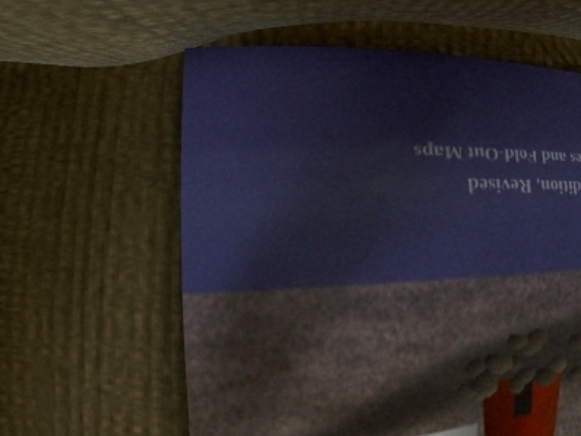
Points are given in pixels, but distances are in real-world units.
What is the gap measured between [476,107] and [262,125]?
0.043m

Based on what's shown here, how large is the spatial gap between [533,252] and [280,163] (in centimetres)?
5.3

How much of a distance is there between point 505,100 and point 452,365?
2.14 inches

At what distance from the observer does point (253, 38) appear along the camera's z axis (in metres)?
0.112

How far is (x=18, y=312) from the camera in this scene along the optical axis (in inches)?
3.88

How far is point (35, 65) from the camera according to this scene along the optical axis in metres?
0.112

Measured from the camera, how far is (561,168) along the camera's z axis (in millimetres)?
98

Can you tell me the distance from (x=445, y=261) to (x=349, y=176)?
2.4 centimetres

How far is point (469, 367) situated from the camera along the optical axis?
90 millimetres

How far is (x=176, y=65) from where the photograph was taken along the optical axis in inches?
4.40

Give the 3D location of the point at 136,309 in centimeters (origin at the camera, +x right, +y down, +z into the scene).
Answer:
(-3.1, 1.8, 10.0)

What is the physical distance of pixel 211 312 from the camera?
8.5 cm

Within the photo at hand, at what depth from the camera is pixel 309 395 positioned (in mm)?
85

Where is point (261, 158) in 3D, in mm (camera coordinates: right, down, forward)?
(-5, -10, 89)

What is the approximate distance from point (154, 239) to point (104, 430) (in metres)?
0.042

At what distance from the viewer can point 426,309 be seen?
90 mm

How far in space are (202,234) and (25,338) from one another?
0.049 m

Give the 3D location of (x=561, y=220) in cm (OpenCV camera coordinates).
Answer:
(5.6, 0.0, 9.7)
